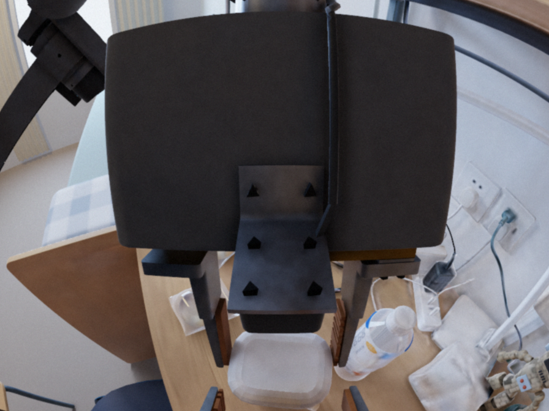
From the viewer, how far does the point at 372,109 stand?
82 mm

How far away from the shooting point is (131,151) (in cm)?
8.7

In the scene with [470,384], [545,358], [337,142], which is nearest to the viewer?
[337,142]

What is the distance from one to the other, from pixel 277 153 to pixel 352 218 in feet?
0.11

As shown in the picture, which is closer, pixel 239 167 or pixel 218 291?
pixel 239 167

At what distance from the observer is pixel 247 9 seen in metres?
0.08

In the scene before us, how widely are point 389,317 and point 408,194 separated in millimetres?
209

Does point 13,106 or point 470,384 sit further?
point 470,384

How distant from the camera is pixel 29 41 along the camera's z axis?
18.5 cm

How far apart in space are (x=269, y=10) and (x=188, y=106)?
1.73 inches

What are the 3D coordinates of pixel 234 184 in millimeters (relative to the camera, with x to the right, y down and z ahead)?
(-13, -7, 89)

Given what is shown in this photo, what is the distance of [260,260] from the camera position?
75mm

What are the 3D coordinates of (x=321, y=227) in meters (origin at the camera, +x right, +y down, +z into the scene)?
(0.014, 0.007, 0.082)

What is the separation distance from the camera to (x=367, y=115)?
0.08 meters

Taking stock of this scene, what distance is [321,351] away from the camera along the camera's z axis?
131 millimetres

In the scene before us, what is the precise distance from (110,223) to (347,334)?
2.088 feet

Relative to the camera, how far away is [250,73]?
0.08 metres
